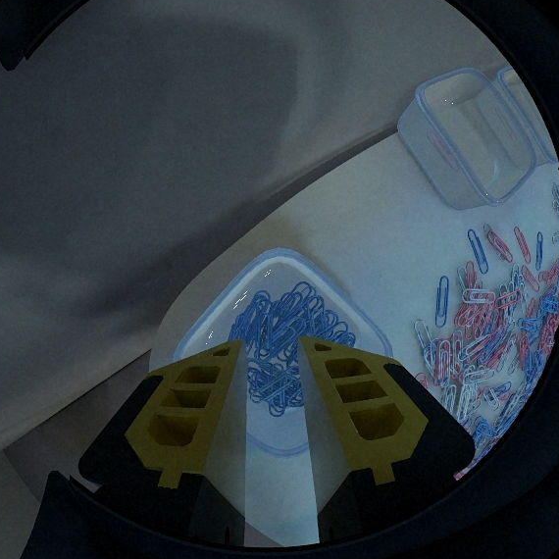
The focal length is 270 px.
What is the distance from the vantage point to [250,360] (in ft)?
0.45

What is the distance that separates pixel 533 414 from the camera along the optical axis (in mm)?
9

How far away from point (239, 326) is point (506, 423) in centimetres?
21.8

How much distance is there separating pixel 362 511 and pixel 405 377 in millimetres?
39

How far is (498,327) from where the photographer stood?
0.14m

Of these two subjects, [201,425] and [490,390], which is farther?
[490,390]

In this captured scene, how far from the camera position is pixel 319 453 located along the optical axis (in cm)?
6.3

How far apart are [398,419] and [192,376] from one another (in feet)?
0.19

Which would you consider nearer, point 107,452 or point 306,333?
point 107,452

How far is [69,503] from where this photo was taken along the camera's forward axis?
0.008m

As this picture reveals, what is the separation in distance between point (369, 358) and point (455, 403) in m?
0.13

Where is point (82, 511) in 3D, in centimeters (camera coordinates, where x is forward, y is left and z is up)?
(0.9, 1.2, -1.4)

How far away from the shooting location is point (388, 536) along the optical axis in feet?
0.03

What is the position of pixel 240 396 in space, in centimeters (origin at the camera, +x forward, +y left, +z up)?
(7.9, 1.2, -3.7)

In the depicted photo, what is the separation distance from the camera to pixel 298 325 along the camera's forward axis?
0.14 meters

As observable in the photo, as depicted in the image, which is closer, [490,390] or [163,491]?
[163,491]

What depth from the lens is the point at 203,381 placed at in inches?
3.07
